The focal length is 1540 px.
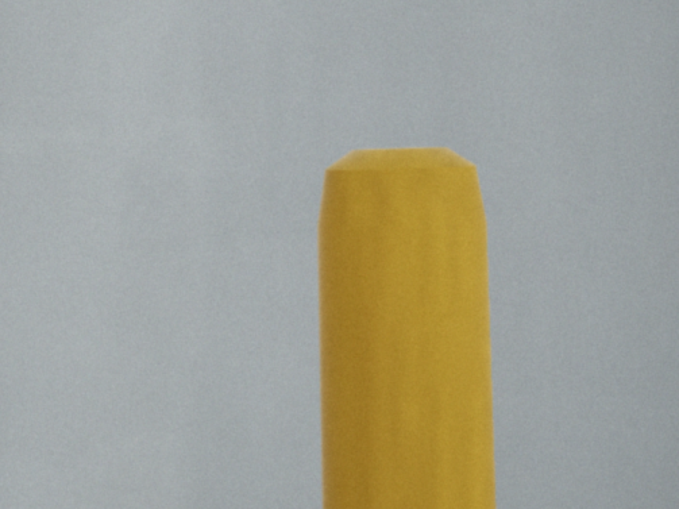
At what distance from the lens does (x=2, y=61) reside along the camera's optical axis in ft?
1.066

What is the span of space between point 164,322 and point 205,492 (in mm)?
36

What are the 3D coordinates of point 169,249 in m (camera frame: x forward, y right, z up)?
(0.322, -0.036, 0.001)

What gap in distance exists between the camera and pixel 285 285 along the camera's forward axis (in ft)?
1.057

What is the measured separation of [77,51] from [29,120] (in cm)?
1.8

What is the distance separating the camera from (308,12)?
32.7cm

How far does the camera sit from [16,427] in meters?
0.319

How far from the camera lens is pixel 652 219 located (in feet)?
1.065

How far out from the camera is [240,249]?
0.323m

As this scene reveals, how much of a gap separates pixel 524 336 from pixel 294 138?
0.063m

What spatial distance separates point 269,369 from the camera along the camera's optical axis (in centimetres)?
32.1

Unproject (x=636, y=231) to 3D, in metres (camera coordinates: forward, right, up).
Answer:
(0.324, 0.062, 0.005)

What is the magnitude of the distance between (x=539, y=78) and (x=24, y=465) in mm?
134

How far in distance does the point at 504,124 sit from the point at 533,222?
0.070ft

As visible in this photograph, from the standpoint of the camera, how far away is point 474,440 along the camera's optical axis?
6.27 inches

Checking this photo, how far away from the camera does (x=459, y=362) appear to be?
0.516 feet

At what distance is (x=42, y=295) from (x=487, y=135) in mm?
99

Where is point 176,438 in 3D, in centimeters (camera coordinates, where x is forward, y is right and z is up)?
(32.0, -3.4, -3.8)
